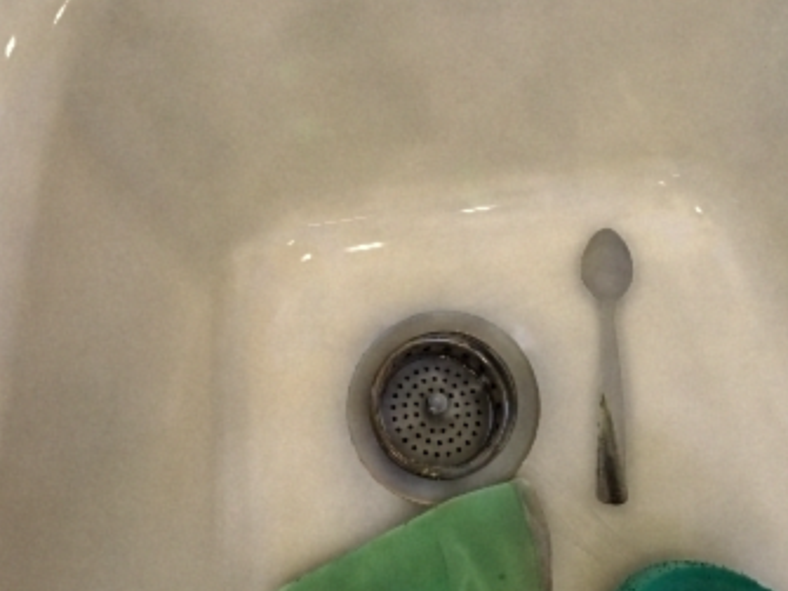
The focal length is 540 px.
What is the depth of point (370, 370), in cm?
32.9
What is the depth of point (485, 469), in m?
0.30
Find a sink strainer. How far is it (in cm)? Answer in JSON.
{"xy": [433, 406], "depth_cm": 32.5}
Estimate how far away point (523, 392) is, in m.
0.33
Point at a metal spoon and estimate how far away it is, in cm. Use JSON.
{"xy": [617, 269], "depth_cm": 35.5}
